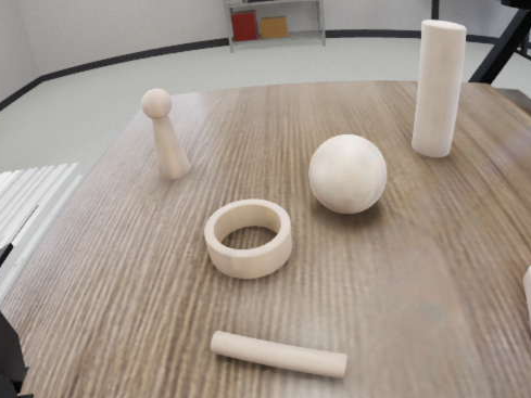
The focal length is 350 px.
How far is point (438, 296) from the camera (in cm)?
13.2
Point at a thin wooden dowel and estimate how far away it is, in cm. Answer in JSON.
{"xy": [252, 348], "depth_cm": 11.7}
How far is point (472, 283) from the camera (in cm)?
13.3
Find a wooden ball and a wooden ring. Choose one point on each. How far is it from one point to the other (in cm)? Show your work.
Wooden ball: at (333, 167), depth ≈ 16.0 cm
Wooden ring: at (218, 227), depth ≈ 17.1 cm
Gap across the image ≈ 6.2 cm
Depth gap = 17.1 - 16.0 = 1.1 cm
Distance = sqrt(gap across the image^2 + depth gap^2) = sqrt(6.2^2 + 1.1^2) = 6.3 cm
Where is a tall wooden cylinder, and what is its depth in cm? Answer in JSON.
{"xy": [445, 64], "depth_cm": 17.7}
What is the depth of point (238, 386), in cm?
11.4
